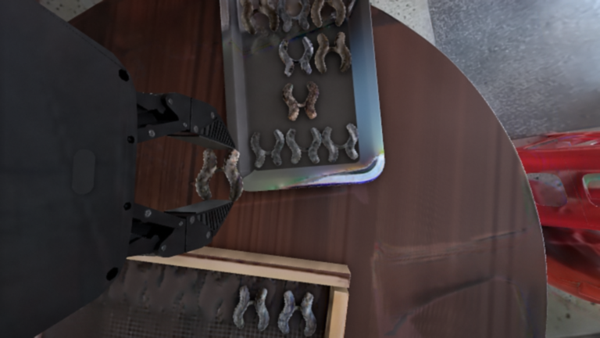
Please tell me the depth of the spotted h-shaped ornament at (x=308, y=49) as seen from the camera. Around 0.252 m
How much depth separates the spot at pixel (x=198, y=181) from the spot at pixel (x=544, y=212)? Around 0.610 m
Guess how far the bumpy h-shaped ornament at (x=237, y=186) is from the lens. Around 0.185 m
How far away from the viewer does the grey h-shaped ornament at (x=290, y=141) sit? Around 0.249 m
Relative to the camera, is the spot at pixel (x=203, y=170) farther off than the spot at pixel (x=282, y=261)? No
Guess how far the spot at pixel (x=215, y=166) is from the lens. Around 0.190 m
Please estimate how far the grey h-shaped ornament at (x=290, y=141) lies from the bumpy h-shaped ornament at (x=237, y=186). Around 0.098 m
